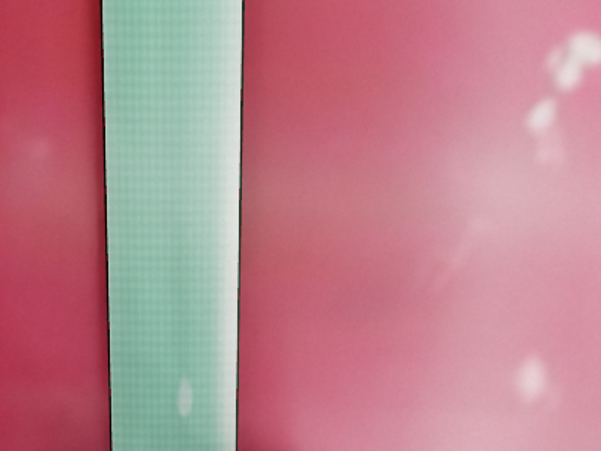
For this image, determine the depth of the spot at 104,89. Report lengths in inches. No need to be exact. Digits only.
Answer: 6
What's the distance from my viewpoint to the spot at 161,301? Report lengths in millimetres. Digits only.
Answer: 149
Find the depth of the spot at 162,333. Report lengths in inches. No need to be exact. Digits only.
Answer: 6
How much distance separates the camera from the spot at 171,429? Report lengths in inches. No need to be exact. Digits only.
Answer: 6
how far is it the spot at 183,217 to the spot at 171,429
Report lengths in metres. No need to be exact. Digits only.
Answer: 0.03
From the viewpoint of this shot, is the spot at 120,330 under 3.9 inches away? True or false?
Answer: false
